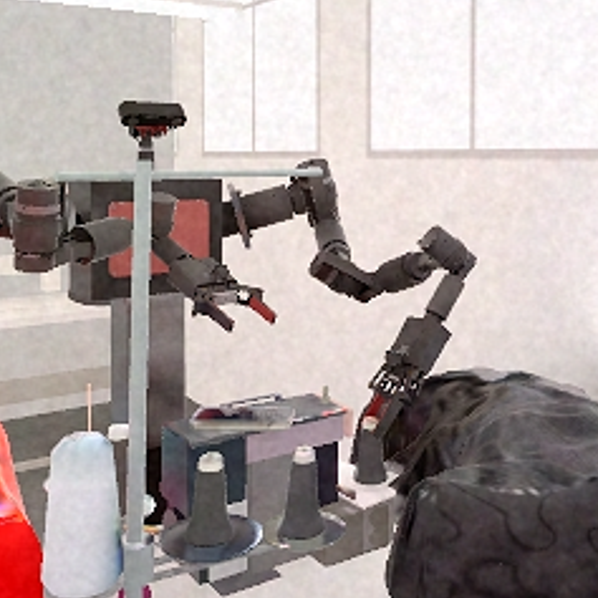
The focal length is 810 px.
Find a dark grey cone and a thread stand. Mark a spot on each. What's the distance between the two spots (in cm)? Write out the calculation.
Dark grey cone: pixel (306, 521), depth ≈ 110.9 cm
Thread stand: pixel (238, 543), depth ≈ 105.5 cm
Offset across the image ≈ 8.4 cm
Depth offset = 110.9 − 105.5 = 5.4 cm
Total distance = √(offset across the image² + depth offset²) = √(8.4² + 5.4²) = 10.0 cm
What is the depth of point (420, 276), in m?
1.649
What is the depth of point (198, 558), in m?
1.015
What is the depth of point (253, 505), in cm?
133.1
